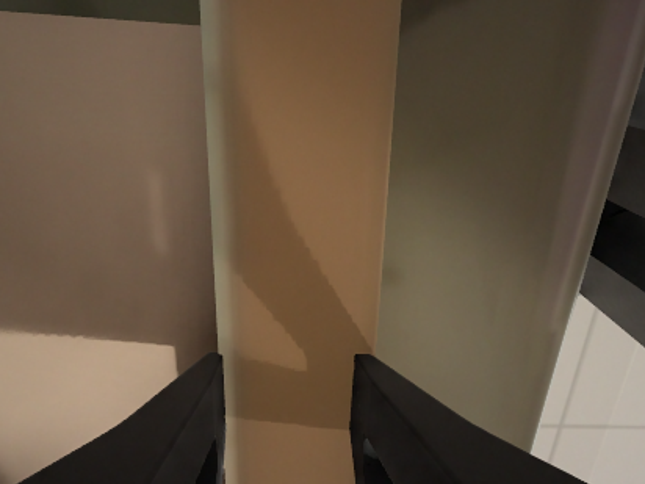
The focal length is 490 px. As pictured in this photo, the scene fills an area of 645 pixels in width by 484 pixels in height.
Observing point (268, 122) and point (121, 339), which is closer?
point (268, 122)

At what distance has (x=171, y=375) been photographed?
10.1 centimetres

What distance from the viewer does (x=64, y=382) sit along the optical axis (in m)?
0.10

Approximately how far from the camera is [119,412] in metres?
0.10

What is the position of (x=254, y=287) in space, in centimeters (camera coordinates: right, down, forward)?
(-1.1, 0.7, 7.7)

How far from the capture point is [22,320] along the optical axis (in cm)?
9.3

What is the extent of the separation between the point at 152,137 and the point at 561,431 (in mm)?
1348

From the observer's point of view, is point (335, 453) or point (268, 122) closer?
point (268, 122)

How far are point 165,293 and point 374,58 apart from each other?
0.189ft

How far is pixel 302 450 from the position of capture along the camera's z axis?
91 millimetres

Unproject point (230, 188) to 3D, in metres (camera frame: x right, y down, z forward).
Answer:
(-0.014, -0.008, 0.071)

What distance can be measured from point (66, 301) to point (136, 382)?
0.02 meters

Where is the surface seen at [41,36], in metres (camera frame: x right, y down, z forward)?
(-0.045, -0.033, 0.074)

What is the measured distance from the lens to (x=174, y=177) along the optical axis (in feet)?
0.28

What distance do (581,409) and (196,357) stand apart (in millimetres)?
1298

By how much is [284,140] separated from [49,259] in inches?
2.08

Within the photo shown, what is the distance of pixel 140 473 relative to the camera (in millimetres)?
41

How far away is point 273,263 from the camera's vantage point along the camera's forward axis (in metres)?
0.08

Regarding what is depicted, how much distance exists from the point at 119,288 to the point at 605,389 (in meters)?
1.31

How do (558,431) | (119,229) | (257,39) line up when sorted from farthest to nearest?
(558,431)
(119,229)
(257,39)

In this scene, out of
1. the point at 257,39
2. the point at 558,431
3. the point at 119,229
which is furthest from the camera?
the point at 558,431

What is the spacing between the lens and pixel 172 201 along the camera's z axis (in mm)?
87

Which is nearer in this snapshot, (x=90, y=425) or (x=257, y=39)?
(x=257, y=39)
